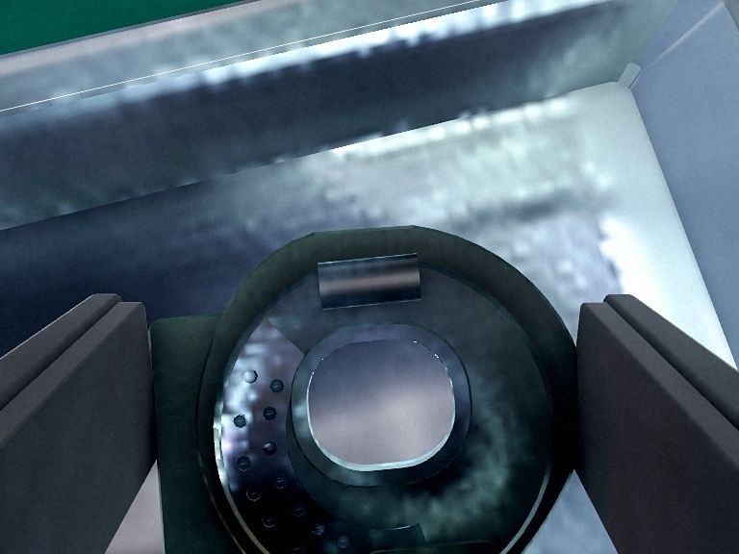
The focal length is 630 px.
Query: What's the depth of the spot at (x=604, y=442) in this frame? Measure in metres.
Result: That's 0.073 metres.
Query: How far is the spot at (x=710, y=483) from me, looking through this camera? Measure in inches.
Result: The camera is 2.0 inches from the spot at (x=710, y=483).
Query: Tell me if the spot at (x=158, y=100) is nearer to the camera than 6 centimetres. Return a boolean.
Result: False
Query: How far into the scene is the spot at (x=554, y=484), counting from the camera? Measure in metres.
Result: Roughly 0.081 metres from the viewpoint.
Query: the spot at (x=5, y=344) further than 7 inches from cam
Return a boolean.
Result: False
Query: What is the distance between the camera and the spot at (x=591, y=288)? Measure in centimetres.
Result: It's about 13.2 centimetres away.
